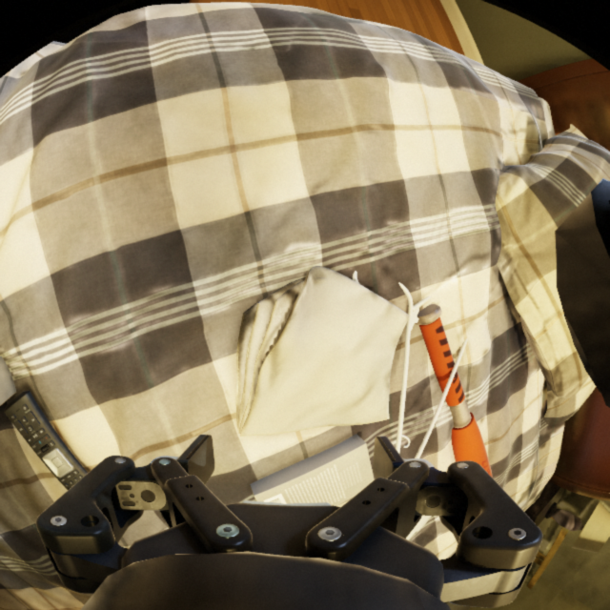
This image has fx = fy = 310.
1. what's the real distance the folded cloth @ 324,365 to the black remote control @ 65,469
35.9 cm.
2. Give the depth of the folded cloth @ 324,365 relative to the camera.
36.0 cm.
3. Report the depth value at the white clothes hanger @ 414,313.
42.7 cm.
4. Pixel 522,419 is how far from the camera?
58.5 cm.
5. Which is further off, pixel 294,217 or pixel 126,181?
Pixel 294,217.
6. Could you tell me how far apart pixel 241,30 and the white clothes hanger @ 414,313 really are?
46.3 cm.
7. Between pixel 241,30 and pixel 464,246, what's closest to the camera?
Pixel 241,30.
